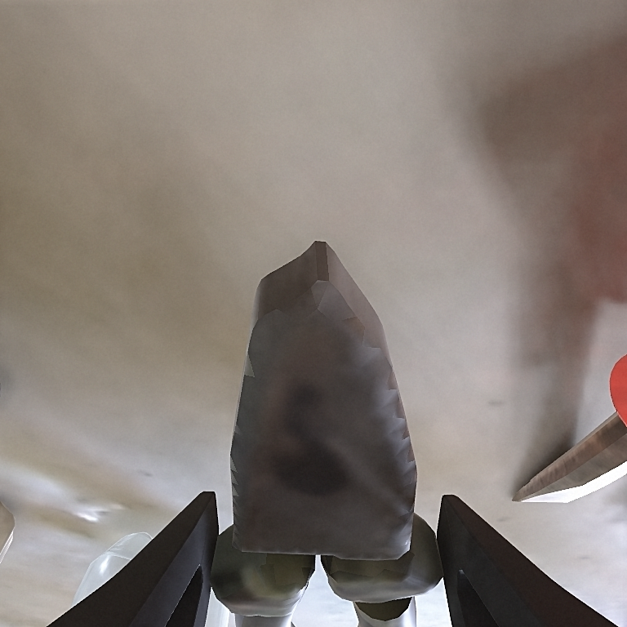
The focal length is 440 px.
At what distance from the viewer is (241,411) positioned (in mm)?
62

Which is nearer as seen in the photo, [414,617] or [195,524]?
[195,524]

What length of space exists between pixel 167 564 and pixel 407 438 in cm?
4.4

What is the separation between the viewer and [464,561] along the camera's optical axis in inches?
3.34

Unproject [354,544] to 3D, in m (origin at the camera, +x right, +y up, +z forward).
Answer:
(0.008, -0.044, 0.085)

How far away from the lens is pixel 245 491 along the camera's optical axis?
0.244 ft

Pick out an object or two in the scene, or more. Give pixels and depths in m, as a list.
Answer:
- chisel (569, 484): 0.170 m
- pliers (332, 386): 0.055 m

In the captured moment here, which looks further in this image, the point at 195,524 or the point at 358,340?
the point at 195,524

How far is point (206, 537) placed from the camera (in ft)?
0.304

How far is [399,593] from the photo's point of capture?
0.312ft

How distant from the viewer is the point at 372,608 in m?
0.100

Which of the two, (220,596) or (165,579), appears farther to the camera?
(220,596)

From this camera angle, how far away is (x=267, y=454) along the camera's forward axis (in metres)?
0.066

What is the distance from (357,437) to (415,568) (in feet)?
0.156

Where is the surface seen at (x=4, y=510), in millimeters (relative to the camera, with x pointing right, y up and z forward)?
(-161, -103, 230)

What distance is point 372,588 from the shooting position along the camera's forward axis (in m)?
0.093

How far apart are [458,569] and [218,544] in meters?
0.052

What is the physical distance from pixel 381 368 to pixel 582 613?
0.045 m
